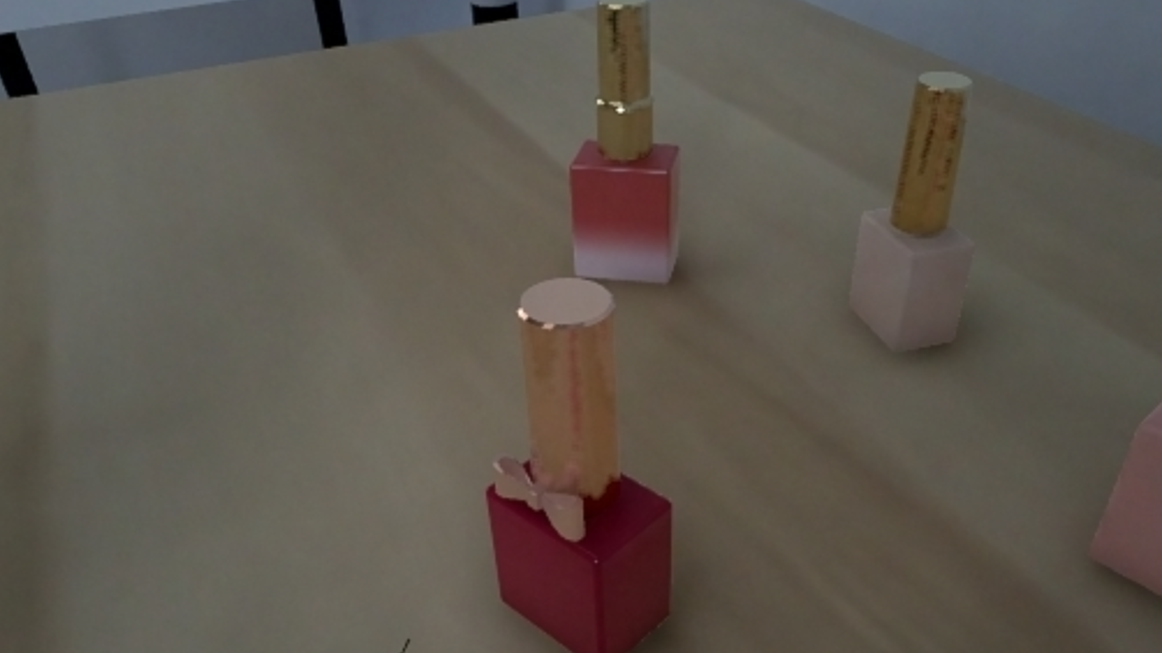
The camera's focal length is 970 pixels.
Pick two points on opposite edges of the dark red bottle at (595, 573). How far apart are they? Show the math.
Actual span ~ 3.7 cm
Opposite edges: (497, 581), (671, 568)
Span in pixels = sqrt((671 - 497)**2 + (581 - 568)**2) = 174 px
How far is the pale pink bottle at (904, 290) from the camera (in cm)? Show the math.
Actual span ~ 3.3 cm
Opposite edges: (891, 349), (918, 233)
Span in pixels = sqrt((918 - 891)**2 + (349 - 233)**2) = 119 px
Distance = focal length * actual span / span in pixels = 970 * 3.3 / 119 = 26.9 cm
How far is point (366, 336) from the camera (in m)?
0.293
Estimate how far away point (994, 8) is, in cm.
45.5
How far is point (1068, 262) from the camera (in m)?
0.322
